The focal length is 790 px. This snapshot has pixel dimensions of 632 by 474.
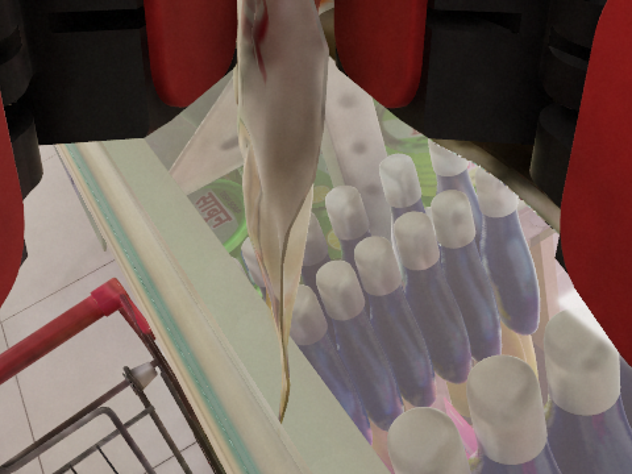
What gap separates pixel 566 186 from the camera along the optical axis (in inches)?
3.44

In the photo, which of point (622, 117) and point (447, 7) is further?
point (447, 7)

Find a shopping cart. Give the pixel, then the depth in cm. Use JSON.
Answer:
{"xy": [17, 353], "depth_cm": 81.1}

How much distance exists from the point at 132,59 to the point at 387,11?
4.0 cm

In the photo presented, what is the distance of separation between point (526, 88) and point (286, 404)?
83mm

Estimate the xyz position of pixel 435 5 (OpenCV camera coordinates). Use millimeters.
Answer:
(17, -33, 115)

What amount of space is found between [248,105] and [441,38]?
5.0 centimetres

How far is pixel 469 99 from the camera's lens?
121 millimetres

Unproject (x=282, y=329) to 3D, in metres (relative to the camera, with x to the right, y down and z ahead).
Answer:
(-0.007, 0.018, 0.153)

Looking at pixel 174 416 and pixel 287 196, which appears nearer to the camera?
pixel 287 196

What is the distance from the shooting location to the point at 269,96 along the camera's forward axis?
14.1cm

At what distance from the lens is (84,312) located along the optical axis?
83.3 cm

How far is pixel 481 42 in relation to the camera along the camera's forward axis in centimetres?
11.7

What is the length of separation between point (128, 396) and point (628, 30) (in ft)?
6.742

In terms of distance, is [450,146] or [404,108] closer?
[404,108]

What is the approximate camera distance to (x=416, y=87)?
0.123 metres

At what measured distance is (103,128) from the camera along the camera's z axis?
123mm

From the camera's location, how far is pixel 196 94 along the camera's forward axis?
5.22 inches
